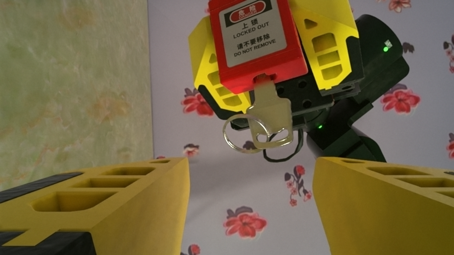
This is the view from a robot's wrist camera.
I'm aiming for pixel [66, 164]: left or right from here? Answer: left
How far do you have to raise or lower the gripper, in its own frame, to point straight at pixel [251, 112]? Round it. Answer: up by 0.01 m
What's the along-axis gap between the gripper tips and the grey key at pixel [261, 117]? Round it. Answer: around 0.03 m
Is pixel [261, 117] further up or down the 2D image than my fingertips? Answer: up
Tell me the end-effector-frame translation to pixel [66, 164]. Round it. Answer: left by 0.19 m, down by 0.10 m, forward by 0.18 m
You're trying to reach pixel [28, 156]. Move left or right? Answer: left
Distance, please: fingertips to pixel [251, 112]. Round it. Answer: around 0.04 m
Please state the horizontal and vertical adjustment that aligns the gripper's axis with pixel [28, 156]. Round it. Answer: left by 0.19 m, down by 0.07 m
